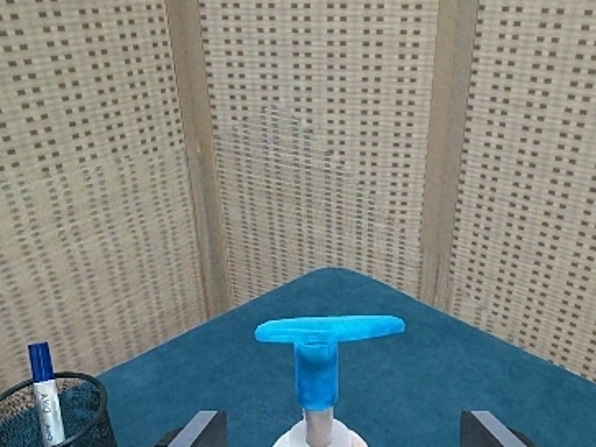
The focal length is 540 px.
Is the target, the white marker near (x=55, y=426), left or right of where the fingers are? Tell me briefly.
Left, as far as I can tell.
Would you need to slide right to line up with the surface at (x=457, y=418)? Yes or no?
Yes.
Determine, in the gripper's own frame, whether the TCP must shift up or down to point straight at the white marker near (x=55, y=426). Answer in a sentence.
The gripper should go down.
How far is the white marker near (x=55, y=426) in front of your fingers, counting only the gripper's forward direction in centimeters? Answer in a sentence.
I'd say 26.5 cm.
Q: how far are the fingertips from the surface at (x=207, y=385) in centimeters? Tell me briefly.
Something like 44.6 cm.
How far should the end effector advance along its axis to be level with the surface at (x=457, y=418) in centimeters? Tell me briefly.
About 37.4 cm along the axis.
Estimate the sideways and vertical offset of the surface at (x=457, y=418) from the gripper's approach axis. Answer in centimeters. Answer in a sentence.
Move the gripper 12.0 cm to the right and 10.2 cm down.
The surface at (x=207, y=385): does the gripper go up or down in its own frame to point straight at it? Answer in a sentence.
The gripper should go down.
